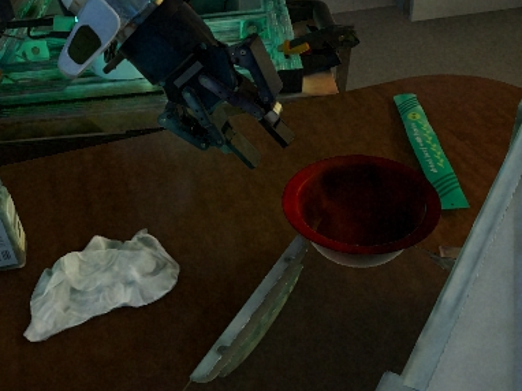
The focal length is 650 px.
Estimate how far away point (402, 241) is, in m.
0.562
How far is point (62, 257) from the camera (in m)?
0.687
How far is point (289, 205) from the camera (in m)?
0.611
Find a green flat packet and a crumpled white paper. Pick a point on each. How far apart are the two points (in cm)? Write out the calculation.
Green flat packet: pixel (407, 103), depth ≈ 87.3 cm
Crumpled white paper: pixel (108, 287), depth ≈ 65.2 cm
Difference across the image ≈ 43.2 cm
Depth difference = 87.3 - 65.2 = 22.1 cm
Distance = √(difference across the image² + depth difference²) = √(43.2² + 22.1²) = 48.5 cm
